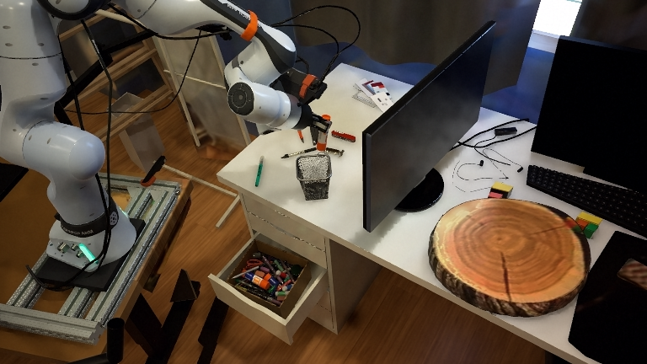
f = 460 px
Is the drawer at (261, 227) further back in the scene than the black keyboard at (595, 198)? yes
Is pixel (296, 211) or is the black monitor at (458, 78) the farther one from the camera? pixel (296, 211)
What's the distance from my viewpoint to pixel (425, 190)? approx. 138 cm
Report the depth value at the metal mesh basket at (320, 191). approx. 142 cm
